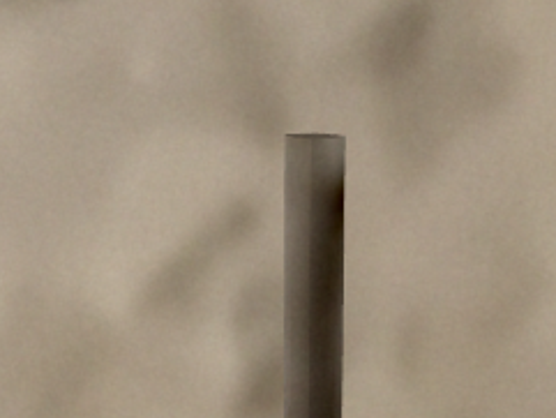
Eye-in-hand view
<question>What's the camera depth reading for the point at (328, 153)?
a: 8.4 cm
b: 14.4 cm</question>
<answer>b</answer>
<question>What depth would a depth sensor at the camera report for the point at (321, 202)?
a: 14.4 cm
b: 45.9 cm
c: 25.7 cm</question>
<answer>a</answer>
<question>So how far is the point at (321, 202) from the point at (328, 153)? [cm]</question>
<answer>0.4 cm</answer>
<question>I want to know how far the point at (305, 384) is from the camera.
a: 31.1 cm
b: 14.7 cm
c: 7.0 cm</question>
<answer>b</answer>
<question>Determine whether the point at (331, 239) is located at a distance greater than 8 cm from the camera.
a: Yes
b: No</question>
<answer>a</answer>
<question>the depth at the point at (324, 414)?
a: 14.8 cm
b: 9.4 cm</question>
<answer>a</answer>
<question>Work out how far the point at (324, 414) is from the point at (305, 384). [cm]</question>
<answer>0.3 cm</answer>
